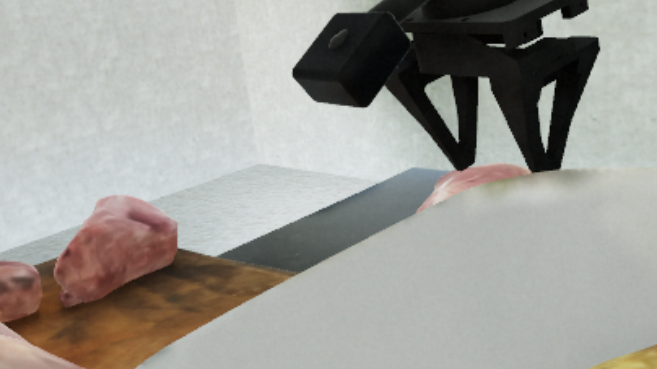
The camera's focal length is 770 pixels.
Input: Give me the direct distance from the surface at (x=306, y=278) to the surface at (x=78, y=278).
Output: approximately 275 mm
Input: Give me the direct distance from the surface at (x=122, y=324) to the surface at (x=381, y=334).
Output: approximately 231 mm
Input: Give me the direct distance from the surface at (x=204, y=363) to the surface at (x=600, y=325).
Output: approximately 144 mm
